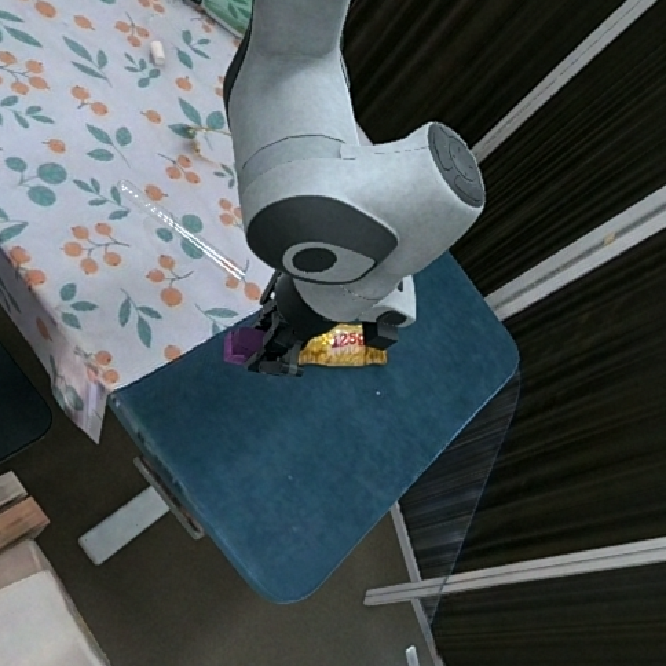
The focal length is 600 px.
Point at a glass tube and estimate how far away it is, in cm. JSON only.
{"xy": [212, 255], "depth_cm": 79.2}
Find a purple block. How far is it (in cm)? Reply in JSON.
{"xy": [237, 348], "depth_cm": 66.7}
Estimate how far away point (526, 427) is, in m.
1.18
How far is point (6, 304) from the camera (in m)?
0.73
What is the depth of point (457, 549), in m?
1.34
